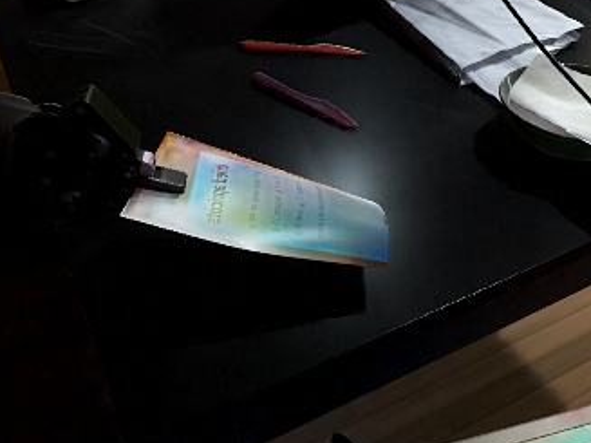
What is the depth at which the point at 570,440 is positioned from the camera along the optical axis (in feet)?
1.423

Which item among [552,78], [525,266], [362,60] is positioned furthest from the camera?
[362,60]

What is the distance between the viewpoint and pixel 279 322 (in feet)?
1.801

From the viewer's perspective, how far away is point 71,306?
1.569 metres

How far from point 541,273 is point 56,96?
1.986 ft

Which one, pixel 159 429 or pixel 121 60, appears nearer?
pixel 159 429

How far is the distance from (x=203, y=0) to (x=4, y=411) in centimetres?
90.7

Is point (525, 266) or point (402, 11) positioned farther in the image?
point (402, 11)

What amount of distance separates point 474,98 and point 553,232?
0.828ft

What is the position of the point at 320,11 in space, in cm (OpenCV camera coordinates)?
(3.9, -32.6, 99.5)

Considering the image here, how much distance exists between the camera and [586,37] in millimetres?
943

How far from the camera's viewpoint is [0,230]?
5.804 ft

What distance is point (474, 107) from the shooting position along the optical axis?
79.6 centimetres

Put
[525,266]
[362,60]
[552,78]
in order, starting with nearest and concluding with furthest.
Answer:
[525,266] < [552,78] < [362,60]

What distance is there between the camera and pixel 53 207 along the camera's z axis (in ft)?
1.748

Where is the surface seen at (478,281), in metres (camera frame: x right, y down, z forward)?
(0.163, 0.053, 0.579)

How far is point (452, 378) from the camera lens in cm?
139.7

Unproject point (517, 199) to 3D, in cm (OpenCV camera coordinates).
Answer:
(22.9, -2.2, 66.2)

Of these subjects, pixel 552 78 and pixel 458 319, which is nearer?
pixel 458 319

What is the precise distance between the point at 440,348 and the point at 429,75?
38.9 centimetres

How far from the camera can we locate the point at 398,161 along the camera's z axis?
71.4cm

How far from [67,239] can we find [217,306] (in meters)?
0.170

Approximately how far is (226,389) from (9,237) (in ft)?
4.673
